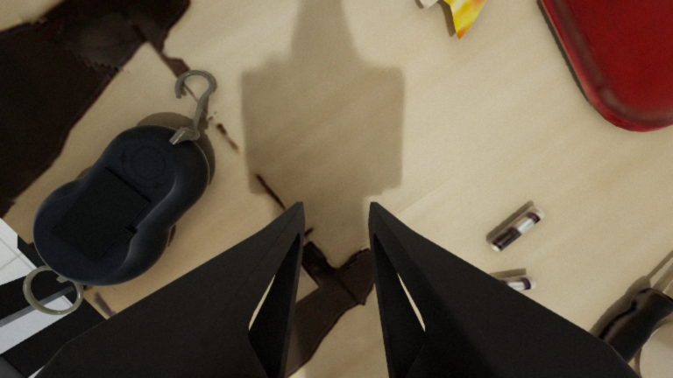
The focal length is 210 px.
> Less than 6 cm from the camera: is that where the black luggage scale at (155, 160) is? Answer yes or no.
no
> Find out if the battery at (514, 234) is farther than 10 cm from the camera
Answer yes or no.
yes
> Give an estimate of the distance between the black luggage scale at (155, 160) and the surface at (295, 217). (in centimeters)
9.8 cm
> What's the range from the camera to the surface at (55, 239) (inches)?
4.7 in
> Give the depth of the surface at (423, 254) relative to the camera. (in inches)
2.0 in
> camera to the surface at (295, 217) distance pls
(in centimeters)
8.1 cm
